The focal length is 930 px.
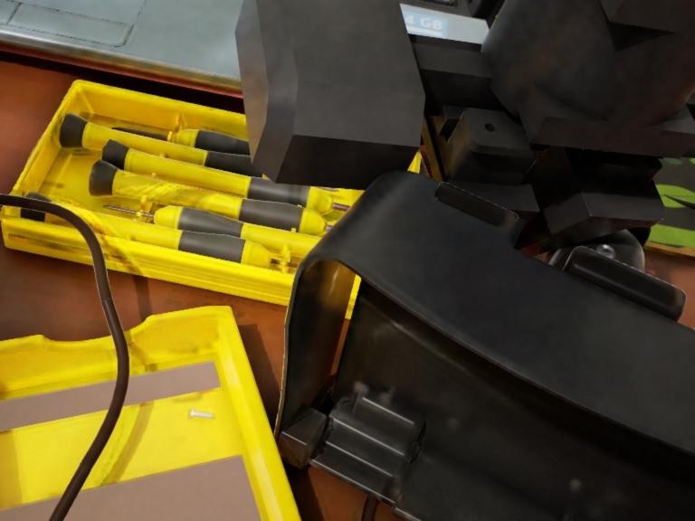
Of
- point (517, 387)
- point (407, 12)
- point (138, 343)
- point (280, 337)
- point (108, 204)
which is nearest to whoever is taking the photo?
point (517, 387)

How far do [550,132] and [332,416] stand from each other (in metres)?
0.107

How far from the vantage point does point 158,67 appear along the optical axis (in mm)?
361

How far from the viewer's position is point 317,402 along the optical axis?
29.7cm

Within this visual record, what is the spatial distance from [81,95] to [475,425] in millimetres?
201

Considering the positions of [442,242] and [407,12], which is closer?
[442,242]

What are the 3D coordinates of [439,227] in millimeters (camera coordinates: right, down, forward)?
(21, -8, 214)

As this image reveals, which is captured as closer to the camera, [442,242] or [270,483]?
[442,242]

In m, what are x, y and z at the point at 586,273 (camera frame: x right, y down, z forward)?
(0.054, 0.003, 0.211)

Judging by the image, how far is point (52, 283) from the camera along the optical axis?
0.311 m

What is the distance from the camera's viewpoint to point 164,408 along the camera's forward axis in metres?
0.284

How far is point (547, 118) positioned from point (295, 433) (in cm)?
11.4

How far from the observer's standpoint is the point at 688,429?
18.2 cm

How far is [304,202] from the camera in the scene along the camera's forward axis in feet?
1.103

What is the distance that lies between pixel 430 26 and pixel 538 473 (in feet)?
0.689

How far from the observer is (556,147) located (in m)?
0.292

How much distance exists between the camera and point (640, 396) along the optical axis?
18.6 centimetres

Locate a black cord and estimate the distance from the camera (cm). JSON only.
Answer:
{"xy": [89, 465], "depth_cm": 25.1}
